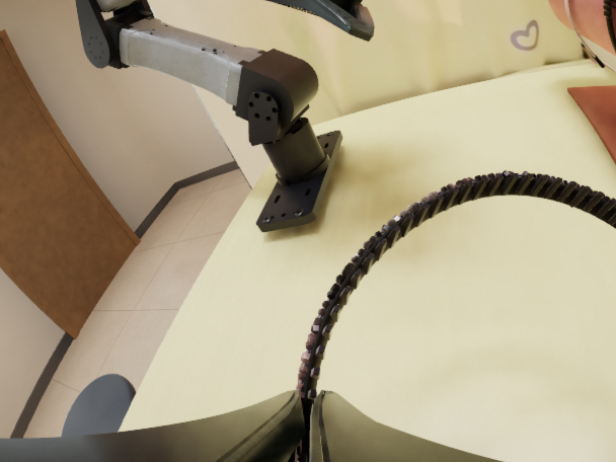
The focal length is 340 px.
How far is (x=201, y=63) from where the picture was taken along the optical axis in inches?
13.20

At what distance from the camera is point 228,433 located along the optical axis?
0.034 meters

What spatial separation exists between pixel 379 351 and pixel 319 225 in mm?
170

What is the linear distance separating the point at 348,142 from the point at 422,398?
0.393 meters

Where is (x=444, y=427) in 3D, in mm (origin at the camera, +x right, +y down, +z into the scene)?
(75, 111, 158)

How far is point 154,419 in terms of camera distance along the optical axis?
0.795 ft

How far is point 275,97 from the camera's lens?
316mm

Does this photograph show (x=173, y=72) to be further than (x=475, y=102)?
No

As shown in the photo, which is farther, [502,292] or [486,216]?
[486,216]

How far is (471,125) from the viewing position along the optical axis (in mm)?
392

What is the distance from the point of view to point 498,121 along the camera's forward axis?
373mm

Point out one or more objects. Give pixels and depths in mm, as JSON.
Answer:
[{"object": "beaded headband", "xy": [553, 186], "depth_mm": 87}, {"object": "black headband", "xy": [607, 0], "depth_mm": 151}]

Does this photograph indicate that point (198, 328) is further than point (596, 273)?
Yes

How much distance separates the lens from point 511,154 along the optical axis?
1.028 feet

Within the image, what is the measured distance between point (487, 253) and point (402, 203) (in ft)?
0.368

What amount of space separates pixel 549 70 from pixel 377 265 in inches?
19.60

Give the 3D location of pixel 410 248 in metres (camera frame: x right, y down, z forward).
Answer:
(0.087, 0.015, 0.277)

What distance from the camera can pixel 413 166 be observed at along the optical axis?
371 mm
